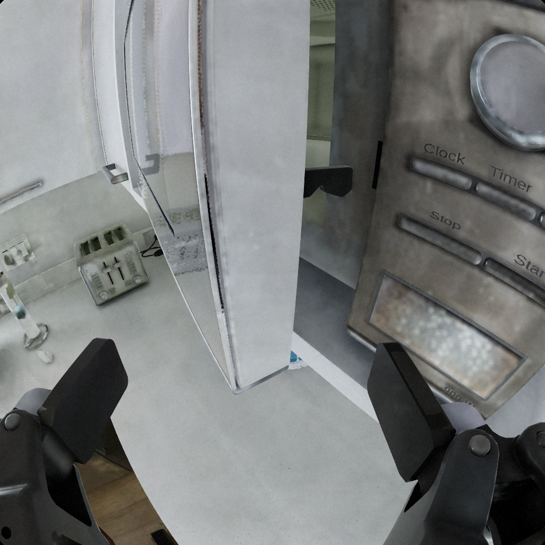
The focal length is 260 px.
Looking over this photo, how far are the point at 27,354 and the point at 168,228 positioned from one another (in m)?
1.07

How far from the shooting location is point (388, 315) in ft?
0.34

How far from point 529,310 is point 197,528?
641 millimetres

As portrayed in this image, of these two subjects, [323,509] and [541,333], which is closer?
[541,333]

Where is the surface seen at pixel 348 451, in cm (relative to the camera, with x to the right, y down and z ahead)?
(17.8, 41.7, 49.9)

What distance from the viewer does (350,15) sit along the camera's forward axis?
0.254ft

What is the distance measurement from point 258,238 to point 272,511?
60.0 centimetres

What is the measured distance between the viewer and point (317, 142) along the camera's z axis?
1.325ft

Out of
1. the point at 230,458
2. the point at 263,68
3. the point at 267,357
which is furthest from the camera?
the point at 230,458

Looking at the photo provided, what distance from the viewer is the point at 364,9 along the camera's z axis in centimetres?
7.1

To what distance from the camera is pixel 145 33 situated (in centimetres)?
7.9

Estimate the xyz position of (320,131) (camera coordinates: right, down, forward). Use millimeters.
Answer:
(92, -274, 456)

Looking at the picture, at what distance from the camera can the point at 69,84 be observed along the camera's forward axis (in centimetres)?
46.1

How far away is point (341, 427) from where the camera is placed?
0.55 m

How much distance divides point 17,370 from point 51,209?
661 mm

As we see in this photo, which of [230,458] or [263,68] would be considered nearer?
[263,68]

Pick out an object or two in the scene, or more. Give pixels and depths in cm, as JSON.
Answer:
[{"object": "toaster", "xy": [117, 250], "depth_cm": 84.5}, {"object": "paper towel holder", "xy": [14, 301], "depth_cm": 60.8}]

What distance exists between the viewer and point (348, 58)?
92 mm
